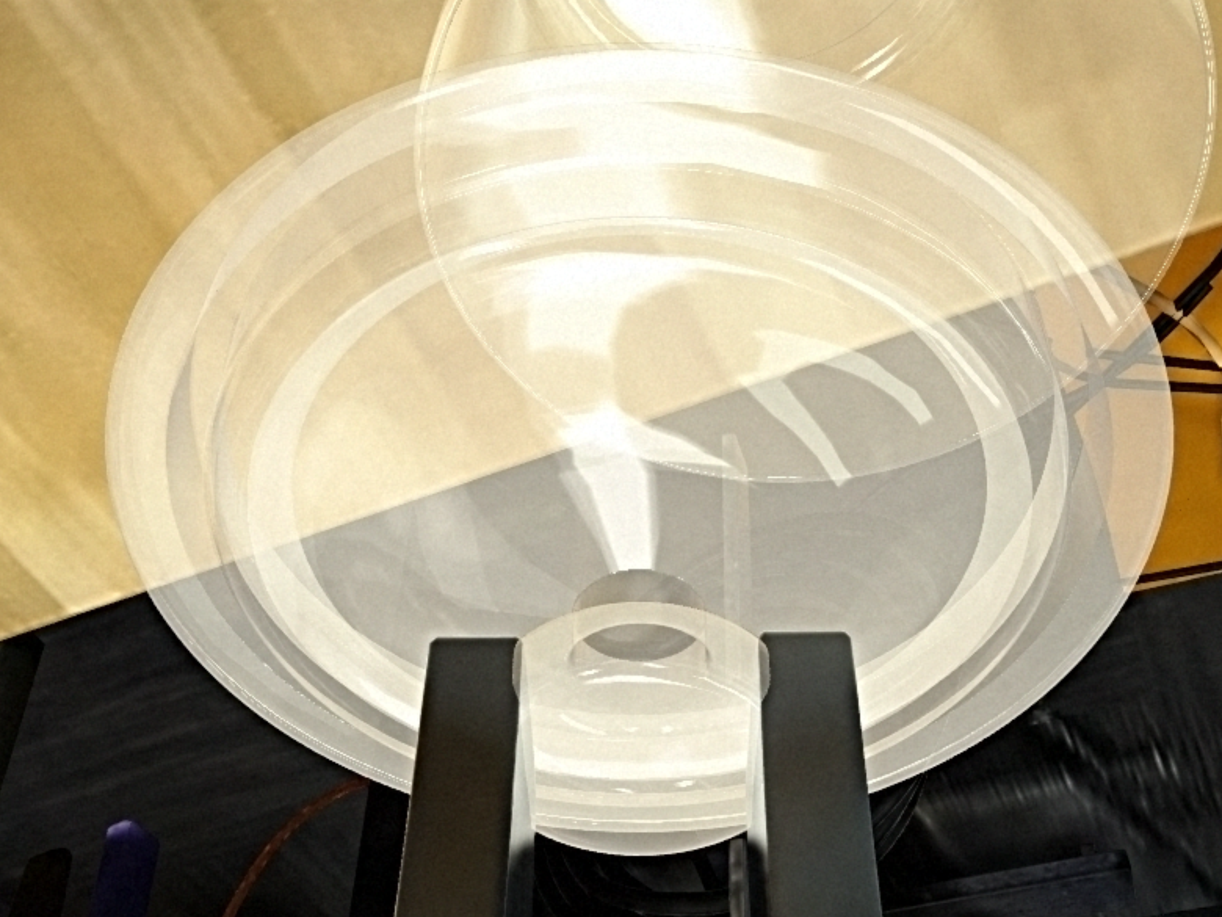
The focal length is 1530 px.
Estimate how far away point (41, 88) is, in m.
0.264
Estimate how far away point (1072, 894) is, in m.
1.592
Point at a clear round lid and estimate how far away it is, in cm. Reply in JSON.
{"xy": [889, 300], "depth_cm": 11.4}
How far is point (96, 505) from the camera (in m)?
0.328
